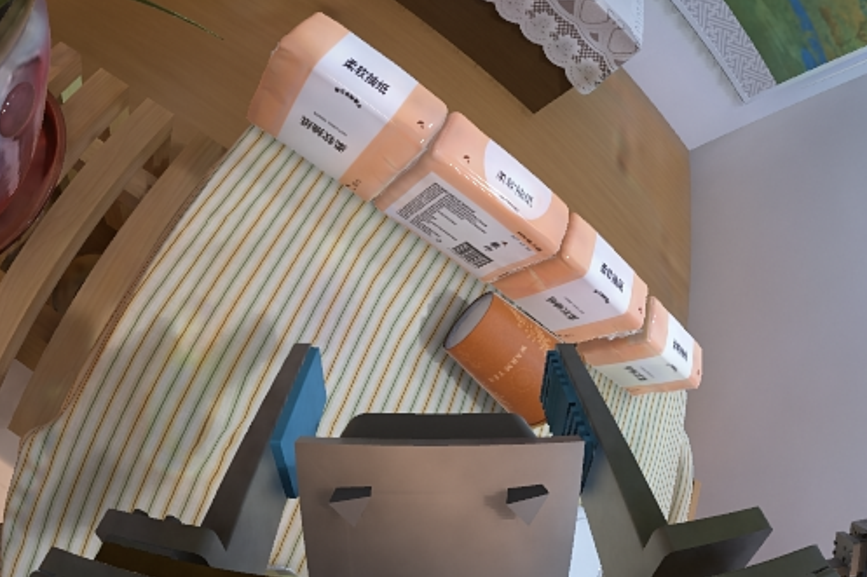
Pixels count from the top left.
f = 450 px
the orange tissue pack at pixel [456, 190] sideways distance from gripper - Right: 15 mm.
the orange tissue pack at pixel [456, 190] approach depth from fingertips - 162 mm.
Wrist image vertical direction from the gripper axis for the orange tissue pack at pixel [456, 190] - Up.
